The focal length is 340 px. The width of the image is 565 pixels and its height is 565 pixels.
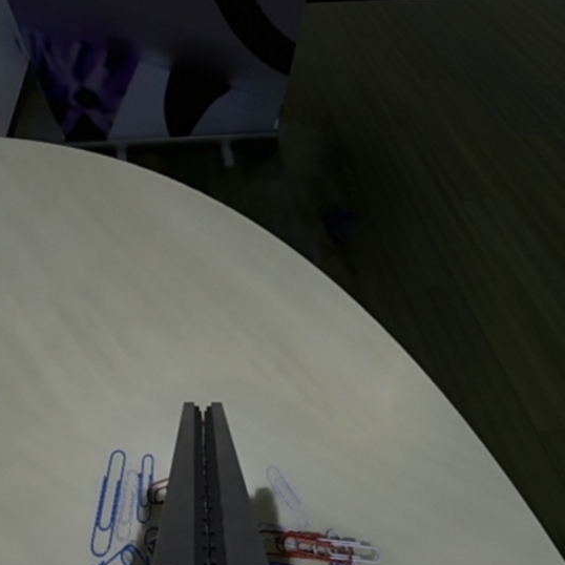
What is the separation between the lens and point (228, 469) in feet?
0.28

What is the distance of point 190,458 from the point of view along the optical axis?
8.6 centimetres

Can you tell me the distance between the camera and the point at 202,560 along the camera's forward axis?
0.06 metres

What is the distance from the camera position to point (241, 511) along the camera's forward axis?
0.07m

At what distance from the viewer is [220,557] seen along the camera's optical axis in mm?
58

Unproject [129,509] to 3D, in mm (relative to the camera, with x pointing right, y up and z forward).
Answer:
(-80, -152, 131)

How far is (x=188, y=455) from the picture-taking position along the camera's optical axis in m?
0.09

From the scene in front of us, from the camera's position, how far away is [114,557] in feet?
0.39

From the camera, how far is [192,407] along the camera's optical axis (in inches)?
4.59

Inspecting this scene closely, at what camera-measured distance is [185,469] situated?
3.18 inches
